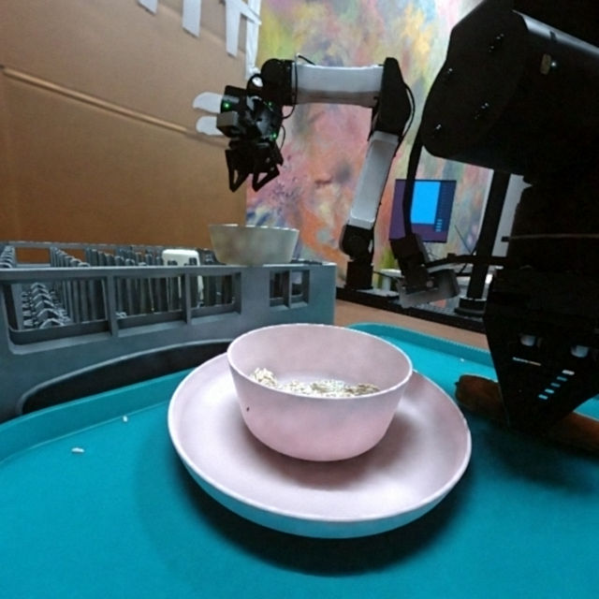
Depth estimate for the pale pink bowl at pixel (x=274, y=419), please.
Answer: 0.138 m.
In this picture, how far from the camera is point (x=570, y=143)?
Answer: 0.128 m.
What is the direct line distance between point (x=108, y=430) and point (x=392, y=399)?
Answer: 0.174 m.
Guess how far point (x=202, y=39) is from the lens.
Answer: 0.810 m.
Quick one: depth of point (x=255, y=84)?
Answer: 0.948 m.
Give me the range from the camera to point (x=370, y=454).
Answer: 0.157 m.
